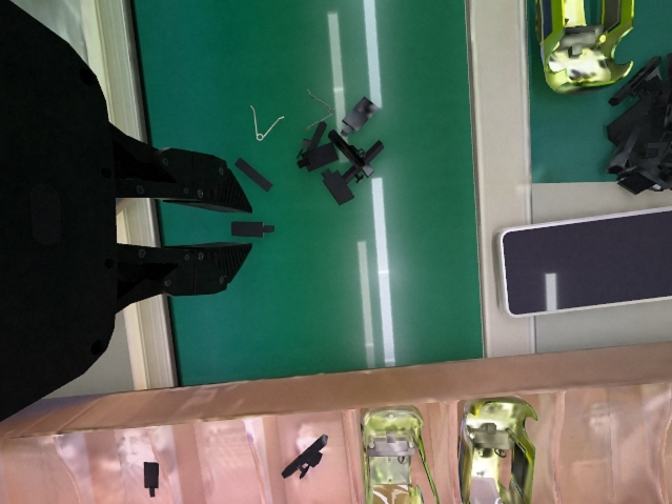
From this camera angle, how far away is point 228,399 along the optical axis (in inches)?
8.12

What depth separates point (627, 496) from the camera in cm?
21.2

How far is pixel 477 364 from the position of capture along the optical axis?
8.42 inches

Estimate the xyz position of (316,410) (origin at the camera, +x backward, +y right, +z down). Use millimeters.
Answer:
(-184, -15, 120)

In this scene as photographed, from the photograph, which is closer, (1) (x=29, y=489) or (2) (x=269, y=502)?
(2) (x=269, y=502)

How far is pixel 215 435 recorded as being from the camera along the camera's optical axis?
234mm

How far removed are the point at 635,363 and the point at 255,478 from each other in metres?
0.343

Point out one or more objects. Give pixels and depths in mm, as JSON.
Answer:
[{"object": "dark grey rectangular block", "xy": [258, 227], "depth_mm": 224}, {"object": "smartphone", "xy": [566, 270], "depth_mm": 207}, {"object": "green toy car shell", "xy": [561, 28], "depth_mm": 177}]

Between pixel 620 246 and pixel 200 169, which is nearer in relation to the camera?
pixel 200 169

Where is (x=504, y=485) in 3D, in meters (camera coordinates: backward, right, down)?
(-0.228, 0.157, 0.217)

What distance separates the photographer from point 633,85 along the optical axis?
199 mm

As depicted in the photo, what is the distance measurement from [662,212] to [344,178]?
0.871ft

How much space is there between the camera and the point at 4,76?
0.148ft

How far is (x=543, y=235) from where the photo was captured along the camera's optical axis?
20.5 centimetres

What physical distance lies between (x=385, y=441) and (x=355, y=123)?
27.9 cm

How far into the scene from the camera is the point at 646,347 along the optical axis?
210mm

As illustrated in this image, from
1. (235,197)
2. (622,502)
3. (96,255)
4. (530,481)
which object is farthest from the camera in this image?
(622,502)

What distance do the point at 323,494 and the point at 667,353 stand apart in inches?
12.70
